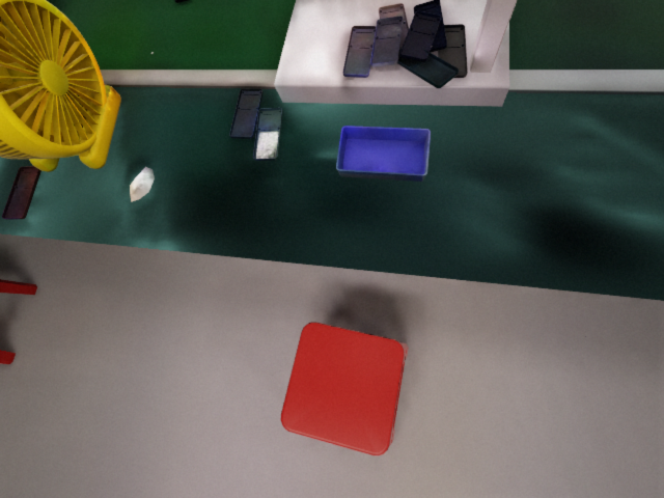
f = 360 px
closer to camera: point (364,391) or point (566,45)?
Point (566,45).
Please report the distance between the lens and point (119,56). I need it in inches.
35.5 inches.
In terms of distance to the camera, which is greater: point (45,6) or point (610,3)?
Point (610,3).
How far apart are the small blue bin near (385,144) and the casing near (415,42) in real space, point to point? I need it in inches.
7.9 inches.
The small blue bin near (385,144) is how far from the camera? I need it in inches.
28.3 inches.
camera to the casing near (415,42) distance pls
I need it in inches.
27.5 inches.
